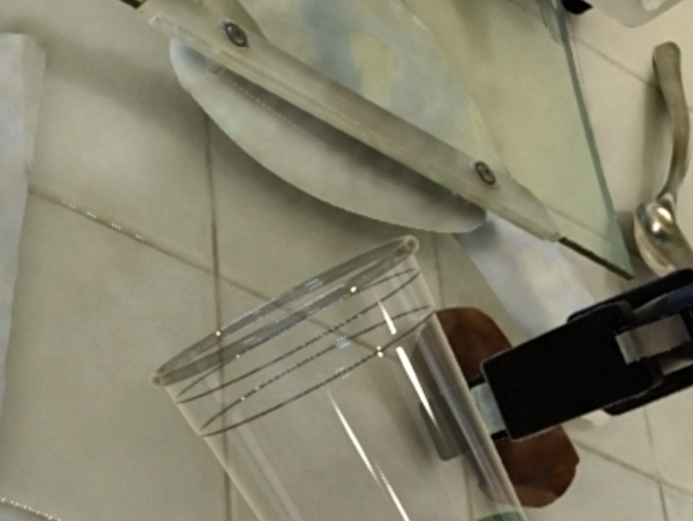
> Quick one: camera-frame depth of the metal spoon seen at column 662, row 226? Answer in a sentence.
I'd estimate 91.6 cm.
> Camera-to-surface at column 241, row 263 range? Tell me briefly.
70.7 cm or so.
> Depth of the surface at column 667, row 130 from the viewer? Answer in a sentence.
I'd say 97.7 cm.
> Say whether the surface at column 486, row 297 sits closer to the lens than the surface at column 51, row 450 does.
no
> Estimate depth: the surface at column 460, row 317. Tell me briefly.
Roughly 73.9 cm from the viewpoint.
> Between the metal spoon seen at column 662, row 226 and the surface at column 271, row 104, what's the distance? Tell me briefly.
Looks like 26.3 cm.
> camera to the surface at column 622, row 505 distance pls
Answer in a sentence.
It's roughly 80.2 cm from the lens.
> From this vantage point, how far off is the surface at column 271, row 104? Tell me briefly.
Close to 70.9 cm.
